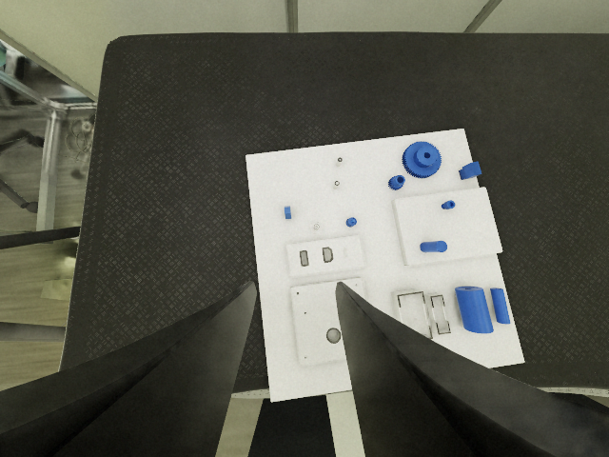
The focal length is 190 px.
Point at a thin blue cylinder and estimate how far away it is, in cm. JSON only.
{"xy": [500, 317], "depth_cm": 28.5}
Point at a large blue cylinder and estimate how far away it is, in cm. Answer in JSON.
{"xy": [481, 323], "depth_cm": 26.5}
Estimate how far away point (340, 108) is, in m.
0.35
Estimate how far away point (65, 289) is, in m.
0.99
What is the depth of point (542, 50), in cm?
36.6
